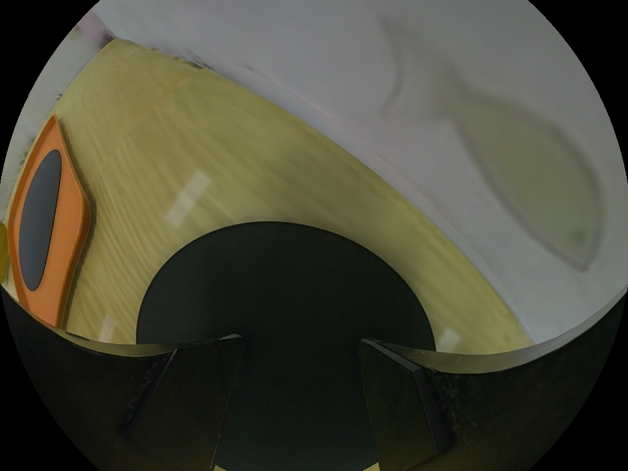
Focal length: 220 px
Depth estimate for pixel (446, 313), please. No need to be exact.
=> Approximately 4 in
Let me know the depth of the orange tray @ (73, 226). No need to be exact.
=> Approximately 4 in
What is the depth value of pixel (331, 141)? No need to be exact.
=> Approximately 5 in
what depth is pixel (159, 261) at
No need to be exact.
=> Approximately 4 in
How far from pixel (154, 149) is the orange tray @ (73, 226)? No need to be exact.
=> Approximately 4 in
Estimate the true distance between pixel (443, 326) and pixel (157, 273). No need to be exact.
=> Approximately 6 in
